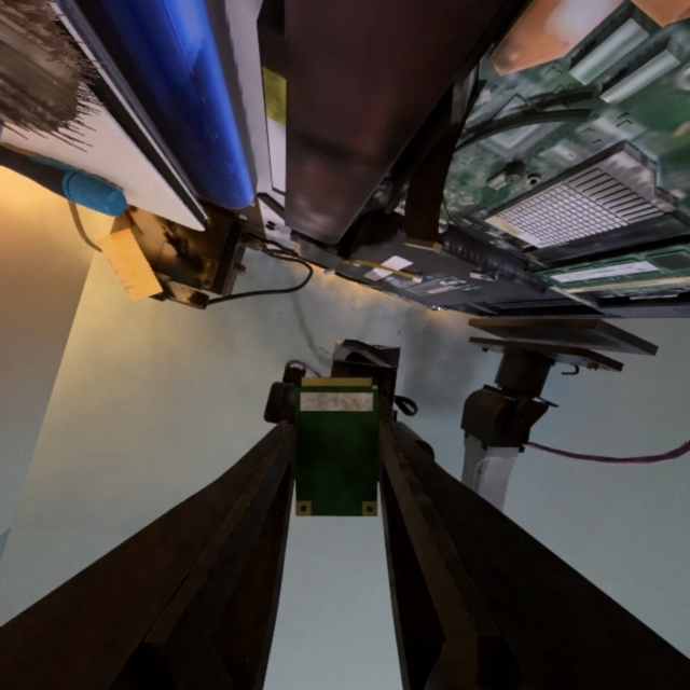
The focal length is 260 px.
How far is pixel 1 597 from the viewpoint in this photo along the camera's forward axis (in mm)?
398

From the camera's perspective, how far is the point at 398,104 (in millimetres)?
76

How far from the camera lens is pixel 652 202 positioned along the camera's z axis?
90mm

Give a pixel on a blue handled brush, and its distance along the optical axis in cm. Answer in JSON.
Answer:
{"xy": [28, 68], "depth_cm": 5.1}

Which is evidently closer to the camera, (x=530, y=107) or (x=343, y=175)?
(x=530, y=107)

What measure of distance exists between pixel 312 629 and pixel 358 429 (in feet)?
2.290

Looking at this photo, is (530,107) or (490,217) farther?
(490,217)

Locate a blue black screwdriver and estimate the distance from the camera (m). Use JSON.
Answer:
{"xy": [81, 189], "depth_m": 0.148}

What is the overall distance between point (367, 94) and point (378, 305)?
0.420 metres

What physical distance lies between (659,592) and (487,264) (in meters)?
1.355

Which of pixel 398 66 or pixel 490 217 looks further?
pixel 490 217

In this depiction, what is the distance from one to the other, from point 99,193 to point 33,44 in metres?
0.129

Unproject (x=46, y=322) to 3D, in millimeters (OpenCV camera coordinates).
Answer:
(-384, -28, 340)

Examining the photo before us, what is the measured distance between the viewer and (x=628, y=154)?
7.8cm

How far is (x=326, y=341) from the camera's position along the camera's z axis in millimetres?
475

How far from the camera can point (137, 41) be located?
0.258ft

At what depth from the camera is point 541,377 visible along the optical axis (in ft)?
1.228

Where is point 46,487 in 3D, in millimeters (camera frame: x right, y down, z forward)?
(-448, 215, 396)

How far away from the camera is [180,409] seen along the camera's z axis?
0.429 m

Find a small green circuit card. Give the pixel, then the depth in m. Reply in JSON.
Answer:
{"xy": [349, 485], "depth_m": 0.096}
